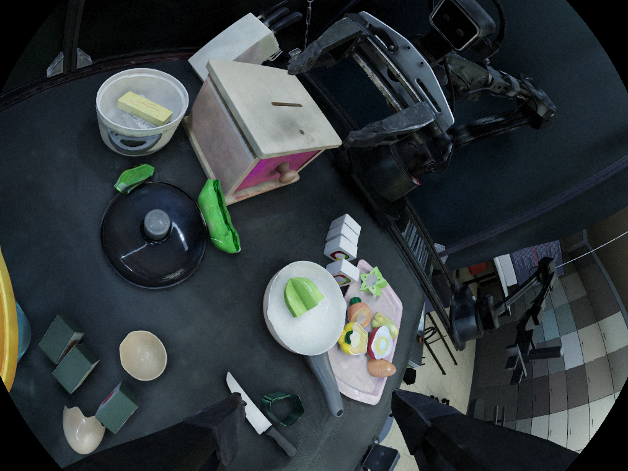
I'd like the distance from the camera to the green sushi slice at (119,402). [m]
0.10 metres.
What's the distance from my viewpoint to the wooden box at (227,134)? [m]
0.23 metres.
Relative to the camera, is pixel (136,395) farther off than the green toy pea pod at (212,215)?
No.
